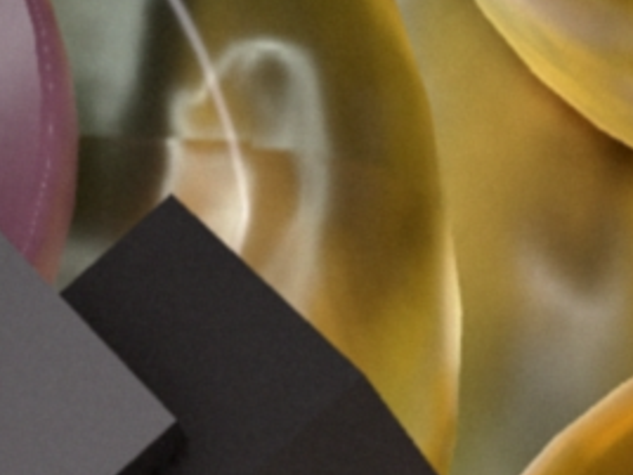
From this vantage point, how far off is the surface at (88, 376) in centimetres? No need to be exact. Answer in JSON. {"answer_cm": 36}
From where this photo was taken, how far away is the surface at (471, 64) in centimetres? No need to be exact. Answer in JSON. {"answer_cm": 80}
Which is closer to the camera if you compare the surface at (27, 327) and the surface at (22, 178)? Answer in JSON. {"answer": "surface at (27, 327)"}
What's the 3D distance the surface at (22, 178) to the surface at (27, 327) in centimetres? No need to be exact. Answer in JSON. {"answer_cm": 12}
distance from camera to the surface at (310, 69) in centimetres? No need to be exact. Answer in JSON. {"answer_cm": 51}
Tell me how far into the scene the surface at (622, 22) sits, measured from the camera. [centimetres] No need to be exact. Answer in JSON. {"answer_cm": 70}
